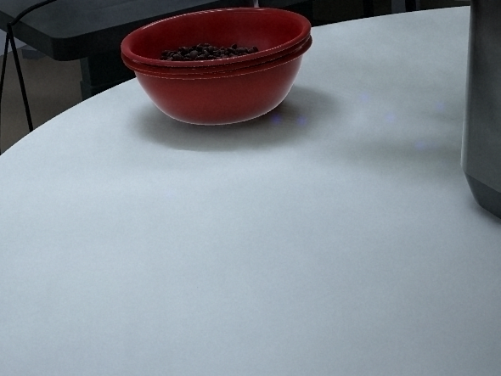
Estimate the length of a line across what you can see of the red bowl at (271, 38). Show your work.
Actual size: about 16.2 cm
Edge pixels: (120, 48), (310, 27)
Size in the image = sqrt((310 - 120)^2 + (48 - 27)^2) = 191 px
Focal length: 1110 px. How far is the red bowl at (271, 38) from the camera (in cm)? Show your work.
Depth = focal length * actual size / size in the image = 1110 * 16.2 / 191 = 94.1 cm
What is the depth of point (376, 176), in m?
0.800
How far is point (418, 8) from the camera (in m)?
1.273
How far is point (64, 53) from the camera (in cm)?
112.4
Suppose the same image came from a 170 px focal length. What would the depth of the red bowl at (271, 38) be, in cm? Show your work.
Depth = focal length * actual size / size in the image = 170 * 16.2 / 191 = 14.4 cm
